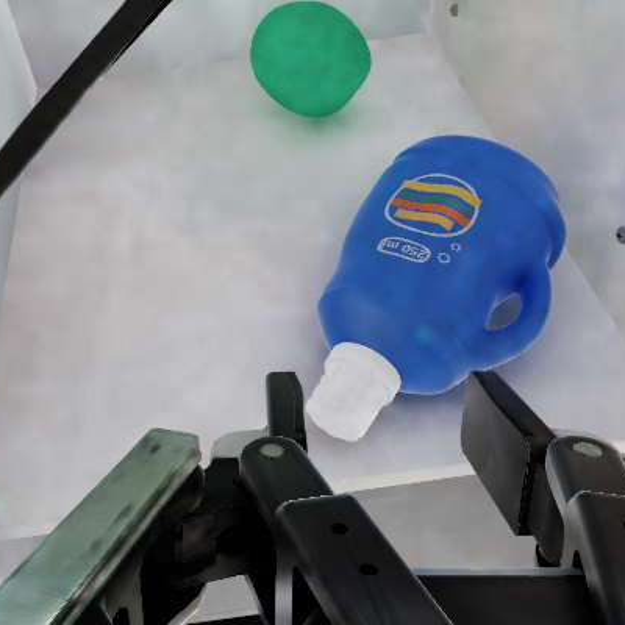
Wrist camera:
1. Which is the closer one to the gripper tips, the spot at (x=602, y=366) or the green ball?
the spot at (x=602, y=366)
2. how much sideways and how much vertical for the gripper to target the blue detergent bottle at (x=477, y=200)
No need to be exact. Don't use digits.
right: five centimetres; up: four centimetres
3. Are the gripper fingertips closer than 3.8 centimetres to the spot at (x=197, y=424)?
no
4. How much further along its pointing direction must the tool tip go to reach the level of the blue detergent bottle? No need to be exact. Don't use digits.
eight centimetres
